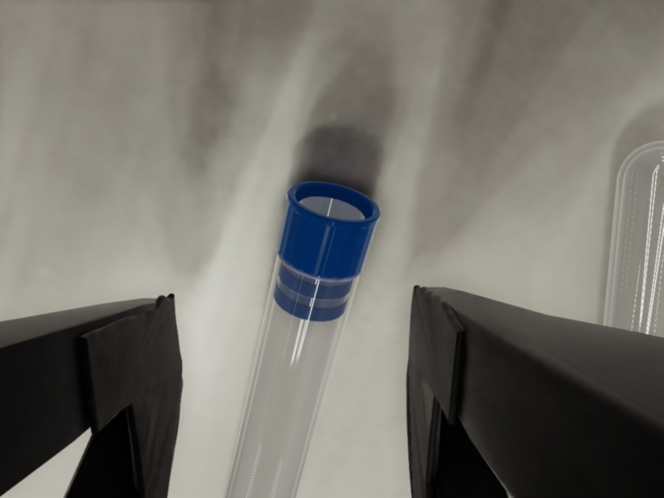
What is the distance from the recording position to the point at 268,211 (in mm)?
103

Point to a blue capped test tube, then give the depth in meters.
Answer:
[291,344], 0.099 meters

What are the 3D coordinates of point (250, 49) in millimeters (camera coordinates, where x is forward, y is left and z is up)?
(92, 11, 26)

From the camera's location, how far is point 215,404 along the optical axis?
0.387ft

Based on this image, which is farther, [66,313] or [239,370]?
[239,370]

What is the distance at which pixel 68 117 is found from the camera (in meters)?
0.094

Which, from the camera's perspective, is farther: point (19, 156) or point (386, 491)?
point (386, 491)

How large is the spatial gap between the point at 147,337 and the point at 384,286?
4.3cm

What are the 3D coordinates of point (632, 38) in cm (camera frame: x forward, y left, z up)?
(9.5, -4.0, 2.8)

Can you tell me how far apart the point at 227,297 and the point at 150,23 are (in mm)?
41

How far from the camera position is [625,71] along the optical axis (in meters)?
0.097

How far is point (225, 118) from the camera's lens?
0.096 m

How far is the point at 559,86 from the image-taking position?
97mm

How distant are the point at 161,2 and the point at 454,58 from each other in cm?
3.9

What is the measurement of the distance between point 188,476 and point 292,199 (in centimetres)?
6.1

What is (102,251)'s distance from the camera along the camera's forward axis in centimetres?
10.4

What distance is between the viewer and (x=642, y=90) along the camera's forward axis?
0.098m
